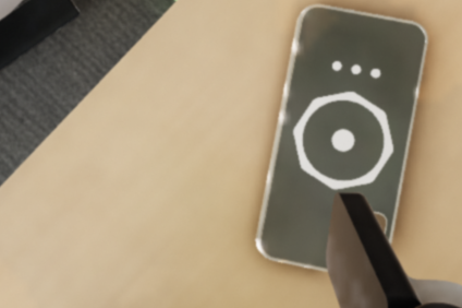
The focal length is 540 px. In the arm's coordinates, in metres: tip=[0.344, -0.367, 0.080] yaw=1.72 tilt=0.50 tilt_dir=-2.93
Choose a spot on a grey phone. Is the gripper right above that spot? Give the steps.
Grey phone: pixel (331, 102)
Where the gripper would land: (183, 180)
Error right in the picture ≈ 0.085 m
Error up in the picture ≈ 0.045 m
Picture right, in the arm's axes = (cos(yaw), sin(yaw)) = (cos(1.72), sin(1.72)) = (-0.149, 0.989)
Picture up, in the arm's axes = (-sin(yaw), cos(yaw)) = (-0.989, -0.149)
Move = error right × picture right + error up × picture up = 0.085 × (-0.149, 0.989) + 0.045 × (-0.989, -0.149) = (-0.057, 0.077) m
Target = tip + move = (0.344, -0.367) + (-0.057, 0.077) = (0.287, -0.290) m
Length of the move = √((-0.057)² + 0.077²) = 0.096 m
Lined up (within 0.02 m)? 0.096 ≥ 0.02, so no
